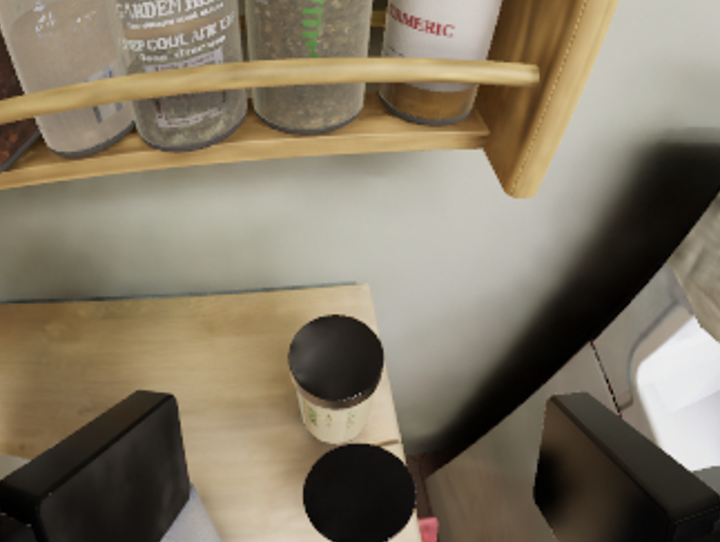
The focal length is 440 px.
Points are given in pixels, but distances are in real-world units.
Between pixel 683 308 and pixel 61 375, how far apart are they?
1.581 feet

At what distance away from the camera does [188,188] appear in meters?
0.264

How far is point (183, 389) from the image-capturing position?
307mm

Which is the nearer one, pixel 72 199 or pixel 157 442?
pixel 157 442

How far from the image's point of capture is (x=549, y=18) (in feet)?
0.383

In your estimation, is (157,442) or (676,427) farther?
(676,427)

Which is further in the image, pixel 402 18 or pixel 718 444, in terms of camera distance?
pixel 718 444

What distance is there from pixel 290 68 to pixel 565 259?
371 mm

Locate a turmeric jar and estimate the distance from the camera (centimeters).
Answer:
[458, 16], 12.9 centimeters

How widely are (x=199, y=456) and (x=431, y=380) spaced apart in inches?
16.32

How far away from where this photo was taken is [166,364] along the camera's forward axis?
0.316m

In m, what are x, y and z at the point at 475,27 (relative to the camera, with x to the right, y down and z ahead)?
(0.040, -0.084, 0.134)

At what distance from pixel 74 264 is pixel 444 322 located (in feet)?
1.206

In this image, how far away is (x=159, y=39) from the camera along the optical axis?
11.4 centimetres

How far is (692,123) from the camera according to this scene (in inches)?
10.72

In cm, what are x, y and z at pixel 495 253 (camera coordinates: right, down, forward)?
(12.0, -1.5, 37.8)

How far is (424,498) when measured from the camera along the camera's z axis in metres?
1.084

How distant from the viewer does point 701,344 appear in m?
0.327
